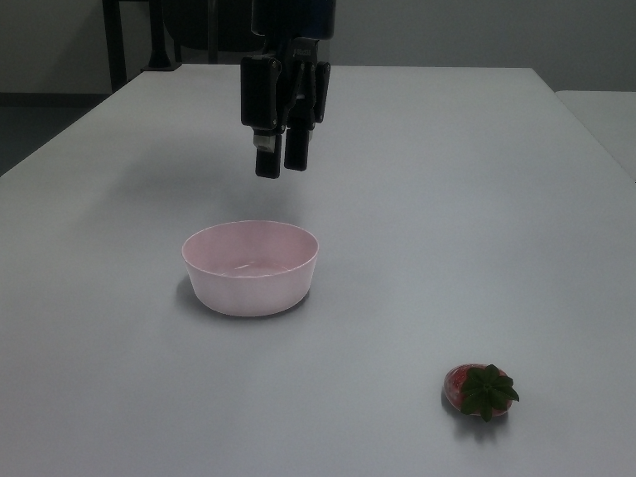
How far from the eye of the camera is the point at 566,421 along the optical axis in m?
0.519

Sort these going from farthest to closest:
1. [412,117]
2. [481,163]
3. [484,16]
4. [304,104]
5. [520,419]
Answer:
[484,16] > [412,117] > [481,163] > [304,104] > [520,419]

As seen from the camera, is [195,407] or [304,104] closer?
[195,407]

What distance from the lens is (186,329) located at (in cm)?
63.1

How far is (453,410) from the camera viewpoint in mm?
530

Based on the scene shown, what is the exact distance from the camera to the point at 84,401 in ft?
1.773

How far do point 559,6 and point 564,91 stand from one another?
70.5cm

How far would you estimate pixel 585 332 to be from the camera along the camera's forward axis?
2.051ft

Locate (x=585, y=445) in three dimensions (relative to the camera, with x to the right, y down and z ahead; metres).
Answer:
(0.171, 0.133, 0.495)

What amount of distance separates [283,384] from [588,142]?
735mm

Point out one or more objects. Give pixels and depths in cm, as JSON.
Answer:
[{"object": "pink bowl", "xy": [218, 262], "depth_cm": 71.5}, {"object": "red strawberry", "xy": [486, 381], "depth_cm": 50.3}]

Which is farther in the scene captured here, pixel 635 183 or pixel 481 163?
pixel 481 163

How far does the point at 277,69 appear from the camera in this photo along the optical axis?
2.109 feet

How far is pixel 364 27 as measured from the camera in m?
2.087

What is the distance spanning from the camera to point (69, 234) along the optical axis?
810mm

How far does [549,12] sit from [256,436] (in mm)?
1801

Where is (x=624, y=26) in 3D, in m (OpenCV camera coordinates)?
(0.801, -0.555, 2.017)

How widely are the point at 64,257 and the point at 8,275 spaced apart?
57mm
